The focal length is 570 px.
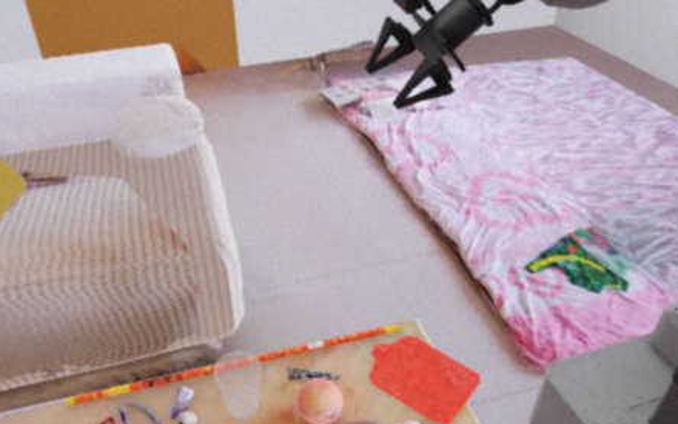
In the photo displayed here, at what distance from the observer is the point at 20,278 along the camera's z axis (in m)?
1.264

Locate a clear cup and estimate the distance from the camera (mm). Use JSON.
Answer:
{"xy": [244, 375], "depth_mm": 963}

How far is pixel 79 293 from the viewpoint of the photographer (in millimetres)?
1297

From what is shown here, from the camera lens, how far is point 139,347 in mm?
1451

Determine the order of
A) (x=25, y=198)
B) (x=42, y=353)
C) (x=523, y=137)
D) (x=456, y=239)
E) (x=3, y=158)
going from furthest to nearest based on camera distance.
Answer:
(x=523, y=137) → (x=456, y=239) → (x=3, y=158) → (x=25, y=198) → (x=42, y=353)

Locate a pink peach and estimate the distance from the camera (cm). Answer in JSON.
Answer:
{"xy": [319, 395], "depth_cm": 90.4}

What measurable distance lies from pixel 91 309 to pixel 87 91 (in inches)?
30.50

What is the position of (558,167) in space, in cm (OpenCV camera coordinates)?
(89.4, -18.2, 243.9)

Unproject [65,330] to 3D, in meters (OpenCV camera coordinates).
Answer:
(-0.667, 0.289, 1.340)

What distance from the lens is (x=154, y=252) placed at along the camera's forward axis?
134.8 cm

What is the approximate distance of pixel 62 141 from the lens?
1819 millimetres

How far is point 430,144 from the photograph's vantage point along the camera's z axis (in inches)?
102.01

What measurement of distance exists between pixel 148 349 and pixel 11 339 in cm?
33.0

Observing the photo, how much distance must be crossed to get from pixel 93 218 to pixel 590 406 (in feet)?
4.084

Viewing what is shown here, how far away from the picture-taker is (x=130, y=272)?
132.2 cm

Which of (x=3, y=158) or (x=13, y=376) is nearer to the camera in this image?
(x=13, y=376)

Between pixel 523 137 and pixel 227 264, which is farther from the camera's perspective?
pixel 523 137

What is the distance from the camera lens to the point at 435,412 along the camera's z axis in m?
0.958

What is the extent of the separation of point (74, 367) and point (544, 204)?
1.712 meters
